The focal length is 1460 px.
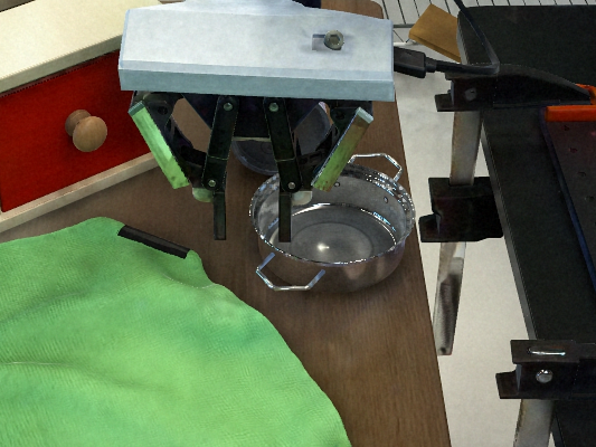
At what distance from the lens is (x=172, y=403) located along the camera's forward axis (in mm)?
777

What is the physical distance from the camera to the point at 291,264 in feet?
2.799

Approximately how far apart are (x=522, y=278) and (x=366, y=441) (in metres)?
0.141

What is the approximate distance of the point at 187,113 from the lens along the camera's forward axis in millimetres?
1010

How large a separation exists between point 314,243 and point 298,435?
166 mm

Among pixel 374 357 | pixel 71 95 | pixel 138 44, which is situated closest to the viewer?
pixel 138 44

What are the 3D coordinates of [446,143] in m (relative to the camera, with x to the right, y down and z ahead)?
(0.228, -0.123, 2.235)

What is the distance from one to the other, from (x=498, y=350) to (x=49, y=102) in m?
1.094

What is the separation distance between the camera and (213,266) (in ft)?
2.890

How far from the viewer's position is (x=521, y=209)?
88.6 centimetres

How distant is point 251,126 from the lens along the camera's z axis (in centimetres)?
82.4

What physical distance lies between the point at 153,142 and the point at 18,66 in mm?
98

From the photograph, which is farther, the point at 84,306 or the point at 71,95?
the point at 71,95

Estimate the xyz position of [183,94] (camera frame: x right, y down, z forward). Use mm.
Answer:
(-64, -72, 812)

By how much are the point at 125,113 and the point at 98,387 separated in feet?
0.695

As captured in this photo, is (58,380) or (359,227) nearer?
(58,380)

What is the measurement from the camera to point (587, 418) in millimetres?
747

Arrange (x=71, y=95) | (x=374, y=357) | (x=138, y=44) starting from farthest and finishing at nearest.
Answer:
(x=71, y=95) → (x=374, y=357) → (x=138, y=44)

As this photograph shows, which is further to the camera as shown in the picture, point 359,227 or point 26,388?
point 359,227

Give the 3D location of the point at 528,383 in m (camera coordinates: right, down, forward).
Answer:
(0.115, 0.080, 0.726)

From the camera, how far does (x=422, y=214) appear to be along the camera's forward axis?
209.2cm

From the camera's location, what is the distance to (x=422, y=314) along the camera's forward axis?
2.783ft

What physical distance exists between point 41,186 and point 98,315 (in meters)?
0.123
